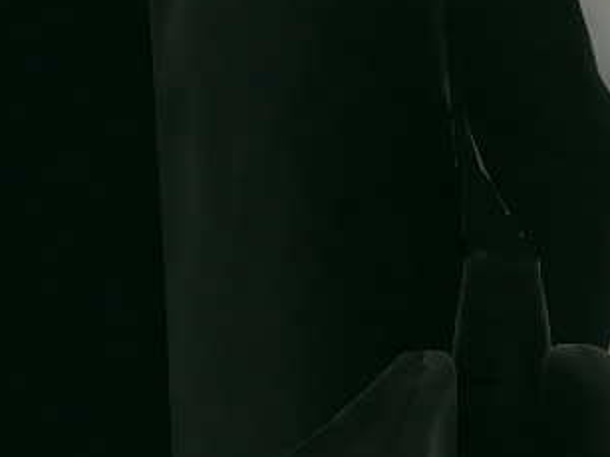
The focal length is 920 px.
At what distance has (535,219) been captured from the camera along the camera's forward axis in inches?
10.89

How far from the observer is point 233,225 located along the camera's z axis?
0.170 meters

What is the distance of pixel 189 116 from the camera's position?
198 mm

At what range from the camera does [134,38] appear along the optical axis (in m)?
0.229

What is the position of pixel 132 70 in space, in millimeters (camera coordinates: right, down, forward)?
(-40, -37, 230)

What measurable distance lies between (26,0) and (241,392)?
0.385 feet

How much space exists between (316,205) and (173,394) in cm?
10.8

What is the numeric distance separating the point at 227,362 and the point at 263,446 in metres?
0.024

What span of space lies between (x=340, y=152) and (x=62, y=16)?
0.430ft

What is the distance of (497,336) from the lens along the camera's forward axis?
0.083 meters

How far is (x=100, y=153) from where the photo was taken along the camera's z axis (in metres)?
0.233

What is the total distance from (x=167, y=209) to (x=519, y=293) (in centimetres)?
14.5

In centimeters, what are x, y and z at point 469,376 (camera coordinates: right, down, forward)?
(1.5, 1.4, 8.3)

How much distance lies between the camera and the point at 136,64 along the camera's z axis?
229 millimetres

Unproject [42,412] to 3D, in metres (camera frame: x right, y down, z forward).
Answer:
(-0.065, 0.047, 0.243)

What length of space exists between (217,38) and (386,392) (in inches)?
4.45

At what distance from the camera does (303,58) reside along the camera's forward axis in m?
0.133

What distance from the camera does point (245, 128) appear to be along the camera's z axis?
0.528 feet
